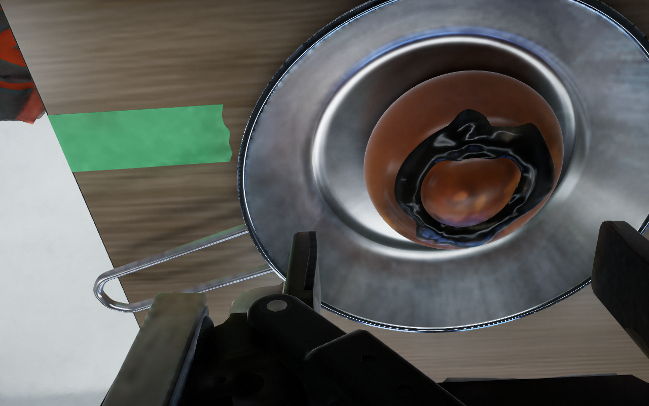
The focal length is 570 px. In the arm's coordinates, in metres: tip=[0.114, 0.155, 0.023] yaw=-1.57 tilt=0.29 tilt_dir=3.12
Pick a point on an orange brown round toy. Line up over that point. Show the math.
Orange brown round toy: at (487, 178)
Spot straight below the gripper: (443, 215)
Offset right in the picture ≈ 0.012 m
Offset up in the picture ≈ 0.014 m
Picture right, in the arm's axes = (cos(yaw), sin(yaw)) = (cos(-1.57), sin(-1.57)) = (0.001, -1.000)
Picture up, in the arm's axes = (-sin(yaw), cos(yaw)) = (1.000, 0.001)
Move = offset right · picture right + offset up · picture up = 0.012 · (0.001, -1.000) + 0.014 · (1.000, 0.001) = (0.014, -0.012) m
Goal = tip + move = (0.114, 0.155) + (0.014, -0.012) = (0.128, 0.143) m
Distance to move = √(0.014² + (-0.012)²) = 0.018 m
Lined up already (within 0.02 m)? 0.018 < 0.02, so yes
